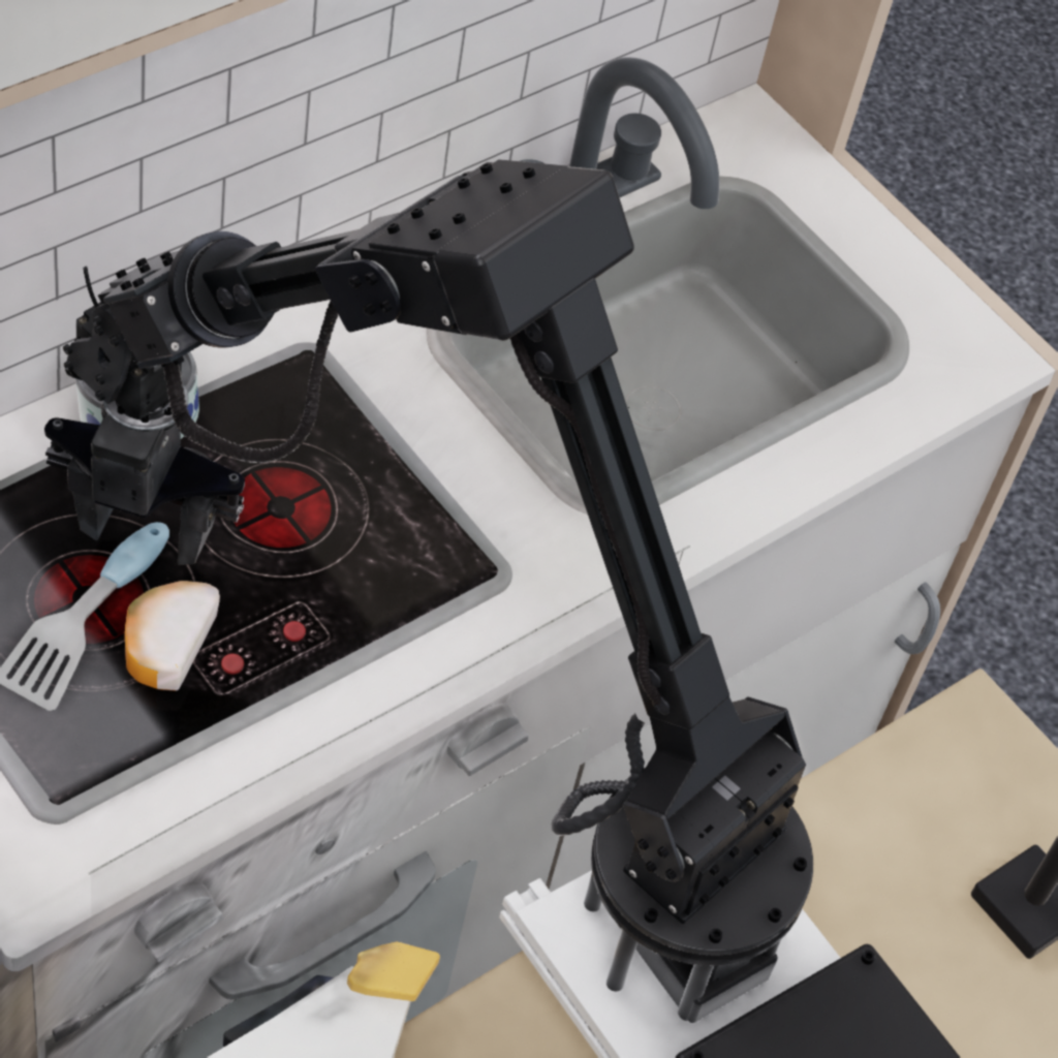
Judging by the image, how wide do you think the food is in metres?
0.04 meters
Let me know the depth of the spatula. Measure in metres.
1.21 meters
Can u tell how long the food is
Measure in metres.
0.06 meters
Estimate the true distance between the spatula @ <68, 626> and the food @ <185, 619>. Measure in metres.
0.06 meters
